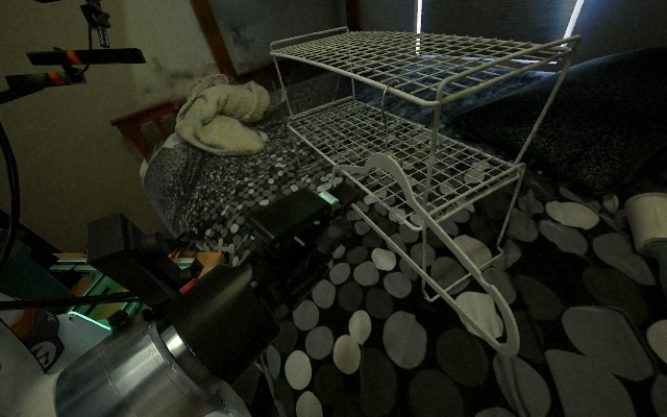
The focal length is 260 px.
Seen from the camera, the cream blanket at (207, 101) lies at a depth of 117.9 cm.
Of the wire shelf at (550, 46) and the surface at (43, 106), the camera is closer to the wire shelf at (550, 46).
A straight line from the white wire rack at (512, 169) to the wire shelf at (550, 46) would be 18.5 cm long.
The white hanger at (509, 347) appears at a camera distance of 23.7 cm.
The estimated depth of the white wire rack at (512, 169) from the camera is 43.1 cm.
The surface at (319, 173) appears at a camera distance of 82.5 cm.
Given the surface at (110, 217) and the surface at (371, 259), the farther one from the lens is the surface at (371, 259).
